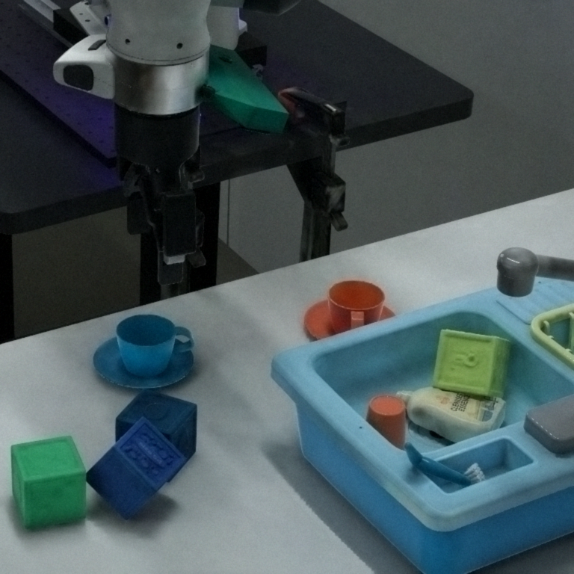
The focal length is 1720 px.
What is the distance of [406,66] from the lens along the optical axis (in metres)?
2.067

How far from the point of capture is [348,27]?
7.112 ft

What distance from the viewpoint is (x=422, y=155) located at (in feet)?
8.986

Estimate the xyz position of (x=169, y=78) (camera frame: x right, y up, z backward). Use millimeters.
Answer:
(-98, 174, -1436)

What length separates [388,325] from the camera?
1.594 meters

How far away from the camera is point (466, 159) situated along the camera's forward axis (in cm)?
263.8

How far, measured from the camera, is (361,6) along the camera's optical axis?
278.5 centimetres

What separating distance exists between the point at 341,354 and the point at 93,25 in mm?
621

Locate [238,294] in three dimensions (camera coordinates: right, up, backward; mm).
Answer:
(-52, -7, -1819)

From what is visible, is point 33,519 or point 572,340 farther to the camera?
point 572,340

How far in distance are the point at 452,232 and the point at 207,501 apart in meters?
0.572

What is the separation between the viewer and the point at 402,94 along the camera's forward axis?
6.554ft

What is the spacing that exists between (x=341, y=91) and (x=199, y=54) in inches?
22.51

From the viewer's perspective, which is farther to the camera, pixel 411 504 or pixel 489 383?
pixel 489 383

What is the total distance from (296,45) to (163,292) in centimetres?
39.9

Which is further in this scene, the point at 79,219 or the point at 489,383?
the point at 79,219

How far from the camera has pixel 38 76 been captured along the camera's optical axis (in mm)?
1968

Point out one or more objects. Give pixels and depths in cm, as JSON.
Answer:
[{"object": "blue mug", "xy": [140, 344], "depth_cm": 170.0}, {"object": "blue block", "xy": [144, 445], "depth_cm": 147.2}, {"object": "yellow green dish rack", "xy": [562, 312], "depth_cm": 161.4}, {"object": "grey toy faucet", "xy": [512, 279], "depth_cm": 132.3}, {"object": "green block", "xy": [469, 374], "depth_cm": 155.7}]
